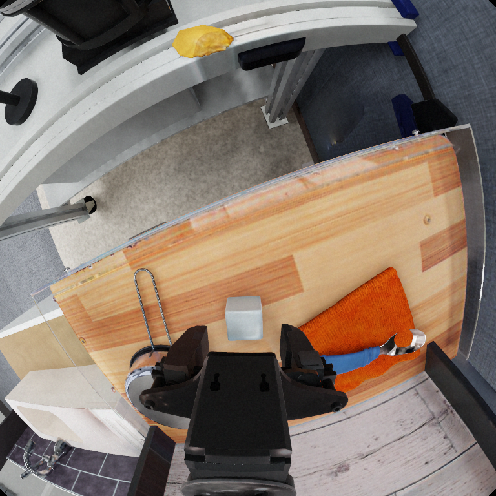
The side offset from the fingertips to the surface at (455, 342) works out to twenty-six centimetres right.
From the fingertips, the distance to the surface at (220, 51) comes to twenty centimetres.
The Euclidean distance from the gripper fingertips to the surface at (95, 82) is twenty-three centimetres.
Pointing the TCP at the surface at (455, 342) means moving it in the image down.
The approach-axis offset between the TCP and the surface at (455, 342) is three centimetres.
